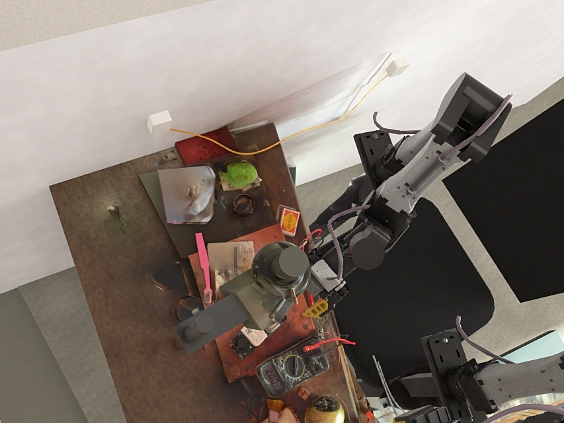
Input: I'm trying to figure out how much farther back the bright green blob at pixel (x=237, y=178) is than the microscope at pixel (x=261, y=303). Any idea?
Output: Close to 221 millimetres.
Input: I'm trying to figure out how much farther back the surface at (x=293, y=164) is than the dark grey multimeter at pixel (x=292, y=375). Any idea?
Output: Close to 597 millimetres.
Input: I want the one farther from the camera, the surface at (x=273, y=255) or the surface at (x=194, y=165).
Output: I think the surface at (x=194, y=165).
Input: Need to know if the surface at (x=449, y=112) is further from the camera than the silvery-grey squarish block at pixel (x=183, y=195).
Output: No.
Input: Tell me the distance between the camera and the pink toothbrush at pixel (x=201, y=246).
Output: Close to 1202 millimetres.
